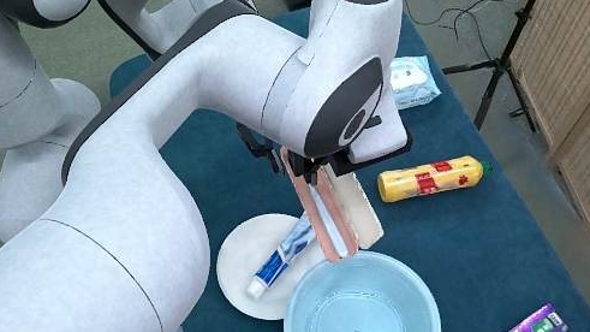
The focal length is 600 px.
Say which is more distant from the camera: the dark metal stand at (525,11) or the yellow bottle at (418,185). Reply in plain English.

I think the dark metal stand.

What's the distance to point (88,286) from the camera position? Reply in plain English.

The depth is 32.6 cm.

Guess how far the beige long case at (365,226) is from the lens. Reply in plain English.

The beige long case at (365,226) sits about 82.7 cm away.

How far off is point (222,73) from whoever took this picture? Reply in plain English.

The camera is 52.8 cm from point (222,73).

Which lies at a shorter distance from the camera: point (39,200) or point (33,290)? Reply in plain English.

Looks like point (33,290).

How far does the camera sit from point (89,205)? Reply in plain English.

Roughly 36.2 cm from the viewpoint.

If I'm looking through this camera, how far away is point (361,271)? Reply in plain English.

Close to 107.1 cm.

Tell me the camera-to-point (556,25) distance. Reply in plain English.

Looks like 193.7 cm.

